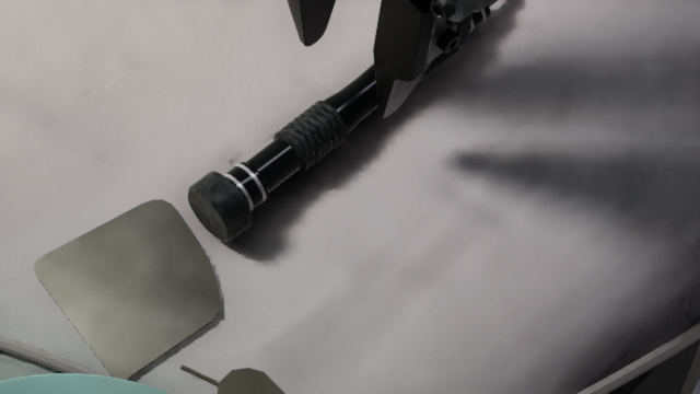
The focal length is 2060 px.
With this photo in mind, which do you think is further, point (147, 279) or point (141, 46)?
point (141, 46)

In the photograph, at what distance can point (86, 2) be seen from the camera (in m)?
0.565

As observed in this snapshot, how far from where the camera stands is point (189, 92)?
1.809 ft

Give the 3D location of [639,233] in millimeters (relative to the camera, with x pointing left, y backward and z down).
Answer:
(-75, -533, 9)

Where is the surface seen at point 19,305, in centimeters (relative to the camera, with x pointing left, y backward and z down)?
(8.3, -51.8, 2.7)

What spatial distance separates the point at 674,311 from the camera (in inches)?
20.85

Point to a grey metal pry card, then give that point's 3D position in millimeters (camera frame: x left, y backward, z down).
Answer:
(129, 306), at (55, -517, 28)

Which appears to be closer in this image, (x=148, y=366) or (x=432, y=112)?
(x=148, y=366)

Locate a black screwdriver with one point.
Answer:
[310, 143]

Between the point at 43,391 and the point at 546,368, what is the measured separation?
0.408 ft

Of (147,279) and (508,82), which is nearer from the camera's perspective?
(147,279)

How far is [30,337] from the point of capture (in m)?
0.514

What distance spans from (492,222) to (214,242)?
72mm

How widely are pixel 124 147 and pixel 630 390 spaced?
14.6 cm

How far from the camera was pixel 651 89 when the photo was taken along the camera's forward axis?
1.822 ft

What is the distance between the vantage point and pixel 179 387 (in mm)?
508

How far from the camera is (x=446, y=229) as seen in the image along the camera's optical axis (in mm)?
532

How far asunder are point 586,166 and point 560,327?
48 millimetres

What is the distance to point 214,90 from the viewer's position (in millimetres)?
552
